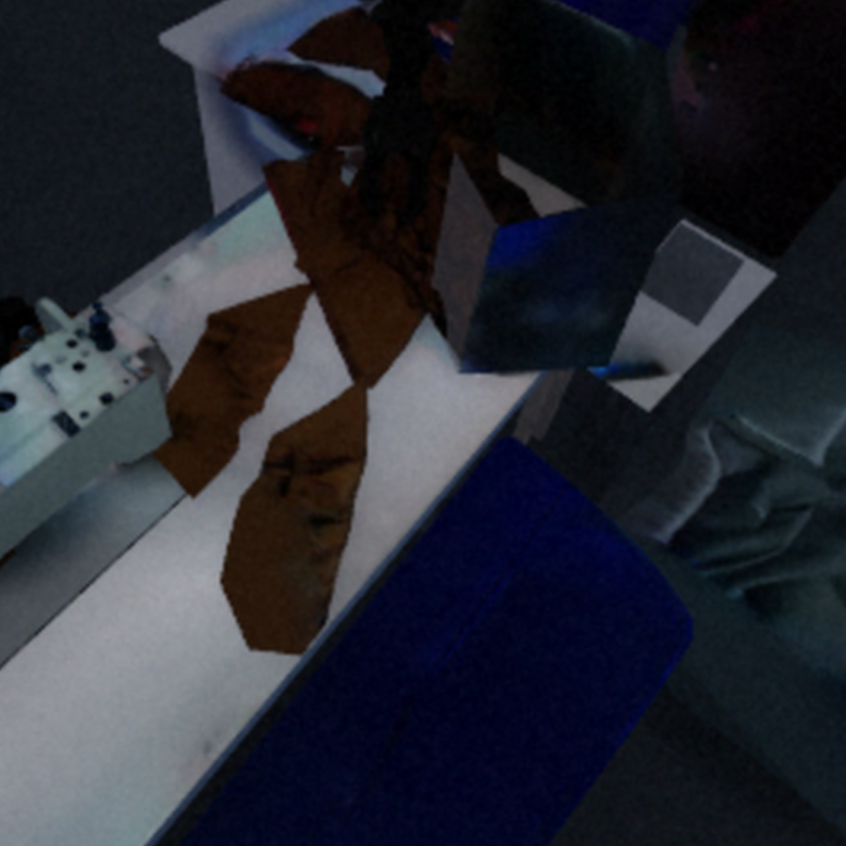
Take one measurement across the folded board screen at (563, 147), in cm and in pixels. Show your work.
Physical span ≈ 49.9 cm
Edge pixels: (549, 370), (573, 10)
Apparent span = √((573 − 549)² + (370 − 10)²) = 361 px
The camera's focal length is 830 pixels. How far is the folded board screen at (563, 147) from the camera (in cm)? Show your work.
Depth = focal length × physical span / apparent span = 830 × 49.9 / 361 = 114.7 cm
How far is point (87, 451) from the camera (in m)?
0.804
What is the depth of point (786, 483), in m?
1.419
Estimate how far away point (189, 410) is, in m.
1.029
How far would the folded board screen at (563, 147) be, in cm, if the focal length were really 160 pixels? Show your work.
Depth = focal length × physical span / apparent span = 160 × 49.9 / 361 = 22.1 cm
